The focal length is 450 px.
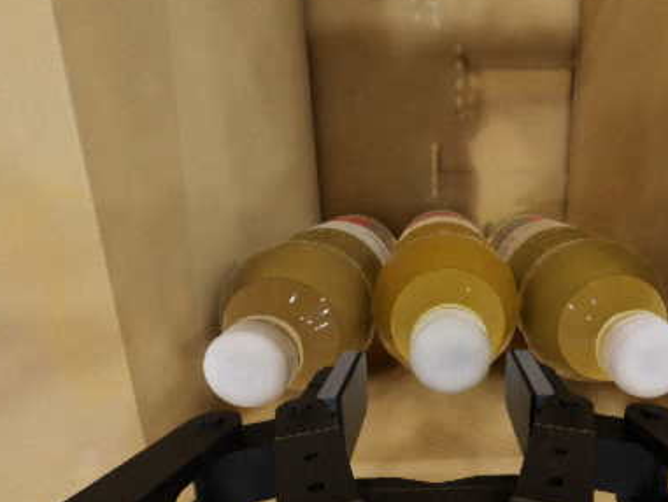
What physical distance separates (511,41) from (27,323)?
0.380 meters

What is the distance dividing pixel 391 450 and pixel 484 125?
12.25 inches

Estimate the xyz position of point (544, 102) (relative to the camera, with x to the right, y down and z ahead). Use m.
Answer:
(0.187, -0.129, 0.379)

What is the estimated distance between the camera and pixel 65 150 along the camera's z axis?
170mm

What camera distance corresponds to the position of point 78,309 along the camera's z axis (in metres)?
0.172

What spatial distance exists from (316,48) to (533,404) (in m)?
0.379

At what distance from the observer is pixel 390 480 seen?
0.080 metres

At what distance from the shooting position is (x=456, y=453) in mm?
165

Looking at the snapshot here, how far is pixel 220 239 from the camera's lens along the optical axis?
0.836 feet

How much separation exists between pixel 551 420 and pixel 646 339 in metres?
0.085

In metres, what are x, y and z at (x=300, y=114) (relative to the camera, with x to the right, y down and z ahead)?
(-0.016, -0.104, 0.396)

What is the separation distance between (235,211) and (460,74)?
238 millimetres

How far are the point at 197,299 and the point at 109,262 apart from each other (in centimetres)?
5.6

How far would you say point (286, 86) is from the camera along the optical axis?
0.366 meters

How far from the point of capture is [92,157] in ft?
0.577

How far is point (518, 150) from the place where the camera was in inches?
15.33

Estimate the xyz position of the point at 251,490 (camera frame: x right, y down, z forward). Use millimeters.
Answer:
(-17, 55, 105)

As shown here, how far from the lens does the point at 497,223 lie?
40.2cm
